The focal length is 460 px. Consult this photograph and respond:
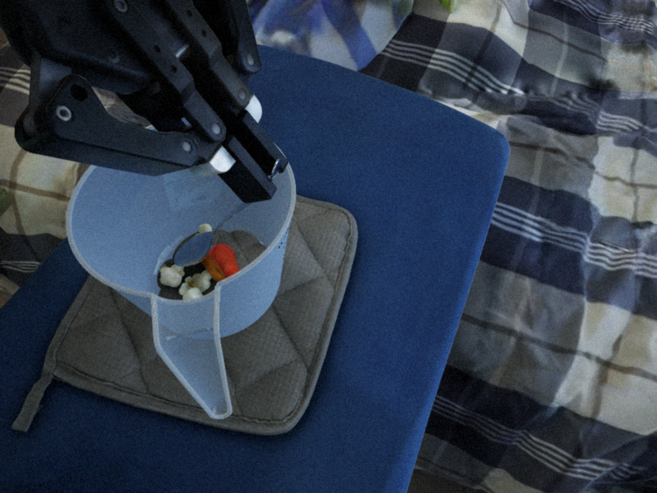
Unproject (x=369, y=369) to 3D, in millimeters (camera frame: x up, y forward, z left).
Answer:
(-97, 363, -32)

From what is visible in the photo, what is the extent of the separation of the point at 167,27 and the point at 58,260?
28.2 cm

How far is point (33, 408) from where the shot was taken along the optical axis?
325 mm

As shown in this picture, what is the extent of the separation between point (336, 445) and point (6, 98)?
67.7cm

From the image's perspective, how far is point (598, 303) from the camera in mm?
623

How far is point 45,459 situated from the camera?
1.029ft

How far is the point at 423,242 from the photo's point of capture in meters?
0.426

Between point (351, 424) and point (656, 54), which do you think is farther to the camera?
point (656, 54)

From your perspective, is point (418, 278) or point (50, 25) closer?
point (50, 25)

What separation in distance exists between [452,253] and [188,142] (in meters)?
0.293

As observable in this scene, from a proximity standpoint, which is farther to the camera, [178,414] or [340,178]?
[340,178]

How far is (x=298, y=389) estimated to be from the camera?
33.7cm

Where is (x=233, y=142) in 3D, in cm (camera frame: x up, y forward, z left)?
(4.8, 21.2, 4.4)

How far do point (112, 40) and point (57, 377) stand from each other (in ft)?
0.882

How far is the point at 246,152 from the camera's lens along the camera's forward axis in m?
0.217

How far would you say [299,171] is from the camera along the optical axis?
456 mm

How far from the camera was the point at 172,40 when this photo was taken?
0.616ft
